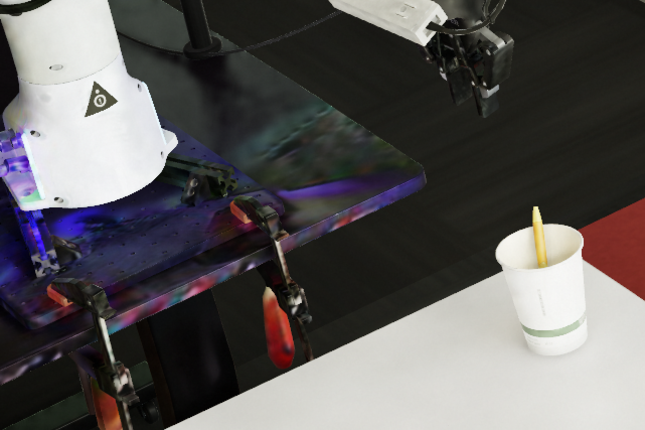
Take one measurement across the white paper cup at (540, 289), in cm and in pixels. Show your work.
True span ≈ 7.3 cm
Opposite edges: (510, 291), (583, 288)
Span in pixels = √((583 − 510)² + (291 − 288)²) = 73 px
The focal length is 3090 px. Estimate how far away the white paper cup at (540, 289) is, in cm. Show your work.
Depth = focal length × true span / span in pixels = 3090 × 7.3 / 73 = 309.0 cm
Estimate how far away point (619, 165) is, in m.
4.936
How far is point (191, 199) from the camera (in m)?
3.296
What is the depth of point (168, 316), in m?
3.267
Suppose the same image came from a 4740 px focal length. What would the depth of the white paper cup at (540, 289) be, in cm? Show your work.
Depth = focal length × true span / span in pixels = 4740 × 7.3 / 73 = 474.0 cm
